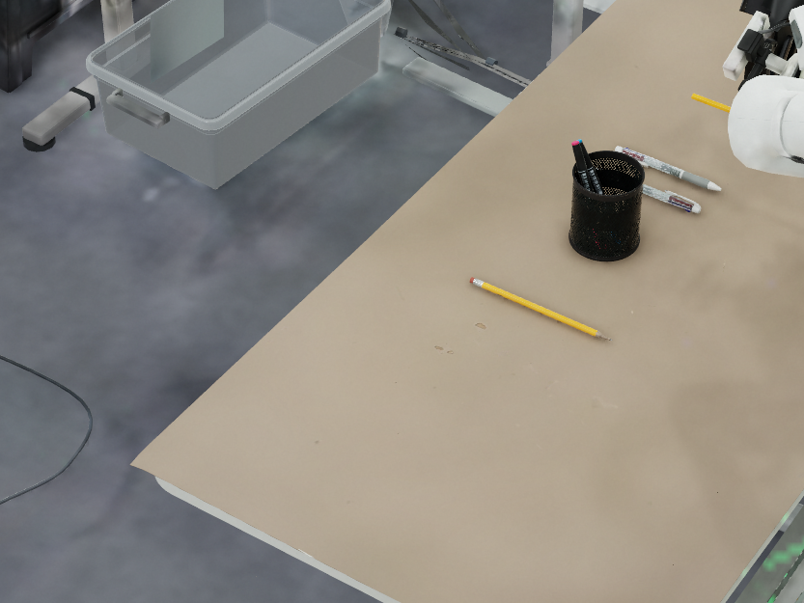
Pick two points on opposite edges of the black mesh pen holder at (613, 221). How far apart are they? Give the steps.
Actual size ≈ 12.7 cm
Edges: (603, 261), (609, 150)
Apparent size = √((609 - 603)² + (261 - 150)²) = 111 px
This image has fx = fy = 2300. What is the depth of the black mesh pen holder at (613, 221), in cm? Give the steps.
Distance = focal length × actual size / apparent size = 2300 × 12.7 / 111 = 263.2 cm
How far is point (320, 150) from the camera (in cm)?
420.3
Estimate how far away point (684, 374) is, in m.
2.49
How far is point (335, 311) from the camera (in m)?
2.56
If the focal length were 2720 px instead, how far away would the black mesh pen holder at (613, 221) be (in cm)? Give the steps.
Distance = focal length × actual size / apparent size = 2720 × 12.7 / 111 = 311.2 cm
